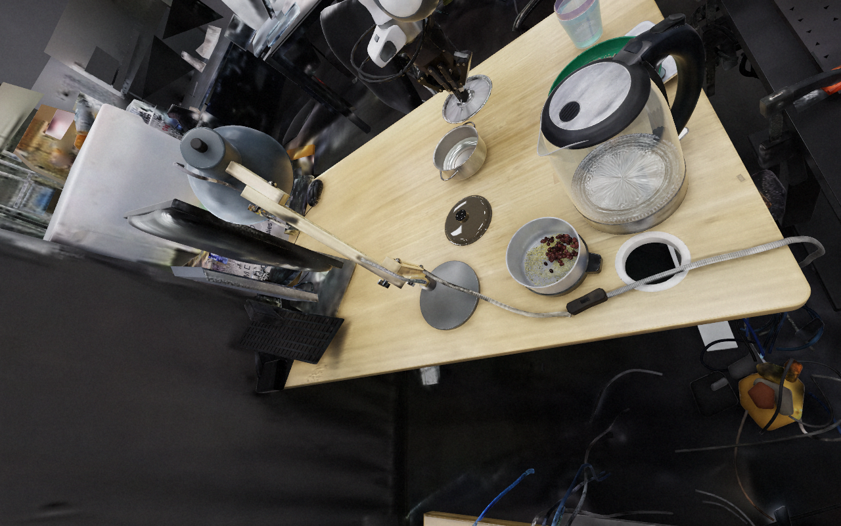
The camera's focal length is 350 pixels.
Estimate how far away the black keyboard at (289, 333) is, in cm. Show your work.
Actual span ≈ 13.1 cm
Edges: (284, 357), (295, 311)
Apparent span = sqrt((295 - 284)^2 + (357 - 311)^2) = 47 px
Depth = focal length * actual span / apparent span = 350 * 13.1 / 47 = 97.6 cm
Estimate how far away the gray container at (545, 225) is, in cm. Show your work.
Actual span ≈ 13.6 cm
Edges: (519, 228), (576, 287)
Apparent span = sqrt((576 - 519)^2 + (287 - 228)^2) = 82 px
Depth = focal length * actual span / apparent span = 350 * 13.6 / 82 = 58.0 cm
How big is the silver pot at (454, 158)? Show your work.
Actual span ≈ 12.1 cm
Edges: (434, 166), (483, 141)
Apparent span = sqrt((483 - 434)^2 + (166 - 141)^2) = 55 px
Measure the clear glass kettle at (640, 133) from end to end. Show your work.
Actual span ≈ 22.2 cm
Edges: (559, 180), (698, 100)
Apparent span = sqrt((698 - 559)^2 + (180 - 100)^2) = 160 px
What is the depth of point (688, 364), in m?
1.067
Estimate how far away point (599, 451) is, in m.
1.136
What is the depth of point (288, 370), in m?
1.021
